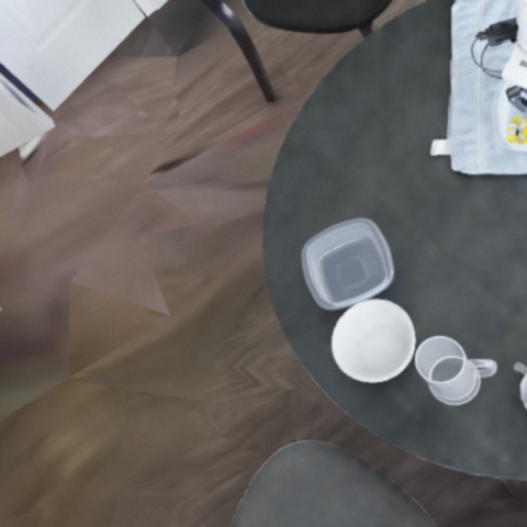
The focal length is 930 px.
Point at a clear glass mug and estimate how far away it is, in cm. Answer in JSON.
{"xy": [464, 381], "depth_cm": 165.6}
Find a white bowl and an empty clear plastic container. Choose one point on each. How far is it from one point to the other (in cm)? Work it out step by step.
White bowl: pixel (363, 354), depth ≈ 183.8 cm
Empty clear plastic container: pixel (343, 250), depth ≈ 193.7 cm
Gap across the image ≈ 20.8 cm
Depth gap = 193.7 − 183.8 = 9.9 cm
Straight-line distance = √(gap across the image² + depth gap²) = √(20.8² + 9.9²) = 23.0 cm
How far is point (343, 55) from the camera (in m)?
2.99
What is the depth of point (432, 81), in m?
1.99
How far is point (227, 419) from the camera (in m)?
2.71
